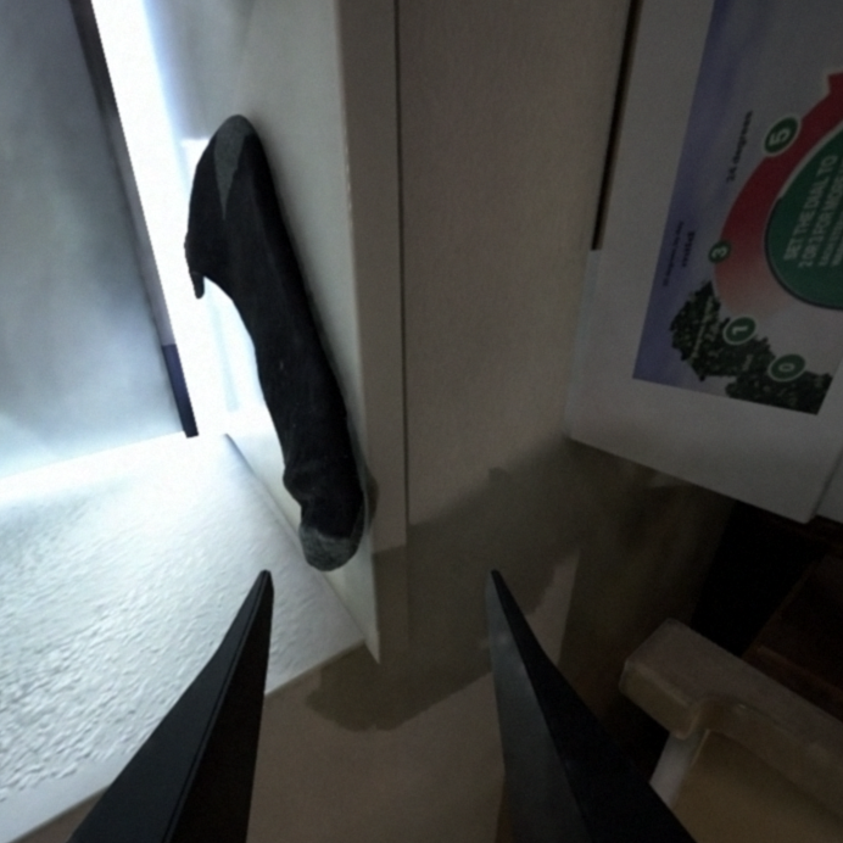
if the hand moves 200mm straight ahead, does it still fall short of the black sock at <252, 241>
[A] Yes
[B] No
B
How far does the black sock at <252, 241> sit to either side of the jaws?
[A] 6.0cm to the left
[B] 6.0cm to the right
A
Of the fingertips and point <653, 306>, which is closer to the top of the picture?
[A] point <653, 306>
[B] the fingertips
A
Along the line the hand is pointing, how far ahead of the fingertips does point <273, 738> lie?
1.5cm
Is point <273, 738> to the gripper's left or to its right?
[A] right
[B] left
B
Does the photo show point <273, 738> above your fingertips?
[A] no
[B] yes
A
